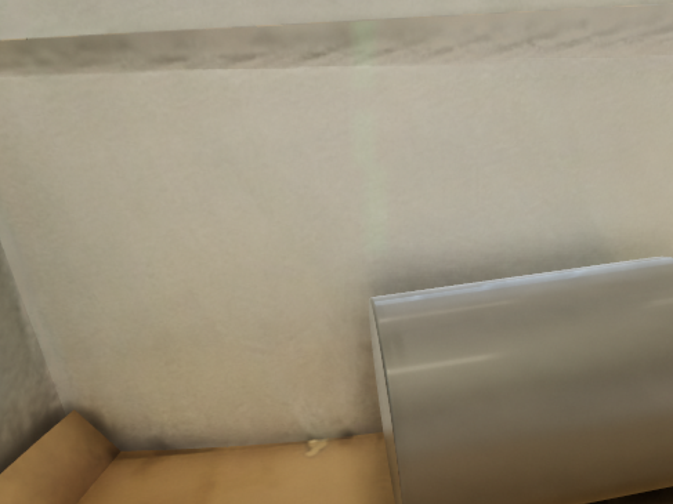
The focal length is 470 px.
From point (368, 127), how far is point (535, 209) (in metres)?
0.04

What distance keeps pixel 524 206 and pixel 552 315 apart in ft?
0.11

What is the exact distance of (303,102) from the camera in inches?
3.53

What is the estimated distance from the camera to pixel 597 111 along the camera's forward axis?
91 mm

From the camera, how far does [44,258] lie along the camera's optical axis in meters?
0.10

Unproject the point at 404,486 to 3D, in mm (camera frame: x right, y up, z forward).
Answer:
(10, -34, 68)

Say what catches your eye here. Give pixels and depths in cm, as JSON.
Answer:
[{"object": "grey cylinder", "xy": [615, 379], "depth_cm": 6.8}]

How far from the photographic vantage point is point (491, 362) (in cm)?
7.0

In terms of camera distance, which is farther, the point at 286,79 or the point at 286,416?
the point at 286,416

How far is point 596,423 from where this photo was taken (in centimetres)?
6.7

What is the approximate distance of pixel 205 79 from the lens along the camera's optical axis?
0.288 feet

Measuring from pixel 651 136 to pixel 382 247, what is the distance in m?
0.06

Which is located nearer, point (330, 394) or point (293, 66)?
point (293, 66)

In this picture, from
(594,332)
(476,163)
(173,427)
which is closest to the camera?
(594,332)

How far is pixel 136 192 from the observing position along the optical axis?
0.10m

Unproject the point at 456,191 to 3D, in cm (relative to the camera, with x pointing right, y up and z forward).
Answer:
(2.6, 1.3, 9.7)

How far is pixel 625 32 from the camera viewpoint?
0.09 metres

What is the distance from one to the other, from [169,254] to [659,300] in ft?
0.30
